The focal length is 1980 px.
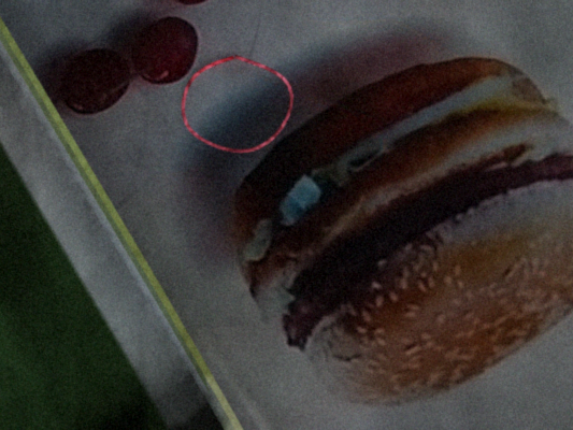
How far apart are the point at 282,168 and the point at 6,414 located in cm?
9.8

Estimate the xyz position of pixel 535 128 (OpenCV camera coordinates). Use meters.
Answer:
(0.067, -0.023, 0.532)

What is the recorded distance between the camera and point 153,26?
21.70 inches

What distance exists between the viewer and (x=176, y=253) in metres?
0.526

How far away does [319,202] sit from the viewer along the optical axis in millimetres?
528

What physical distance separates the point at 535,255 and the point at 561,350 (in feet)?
0.088

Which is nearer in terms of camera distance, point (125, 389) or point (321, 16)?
point (125, 389)

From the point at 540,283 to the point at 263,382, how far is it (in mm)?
77

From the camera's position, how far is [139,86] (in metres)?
0.544

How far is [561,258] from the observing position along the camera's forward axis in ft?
1.700

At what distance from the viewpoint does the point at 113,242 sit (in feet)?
1.715

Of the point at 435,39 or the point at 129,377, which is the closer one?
the point at 129,377

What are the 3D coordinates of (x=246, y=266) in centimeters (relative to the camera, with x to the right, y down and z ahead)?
(-1.1, 1.4, 52.3)

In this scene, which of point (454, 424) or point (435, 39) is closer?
point (454, 424)

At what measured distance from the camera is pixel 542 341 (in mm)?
510

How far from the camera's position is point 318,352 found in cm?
51.3

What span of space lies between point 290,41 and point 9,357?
117 millimetres

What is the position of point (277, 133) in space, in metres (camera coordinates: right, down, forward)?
(-0.002, -0.022, 0.536)

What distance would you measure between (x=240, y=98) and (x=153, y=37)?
0.031 metres

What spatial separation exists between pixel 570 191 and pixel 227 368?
102 mm

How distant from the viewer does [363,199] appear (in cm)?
52.8
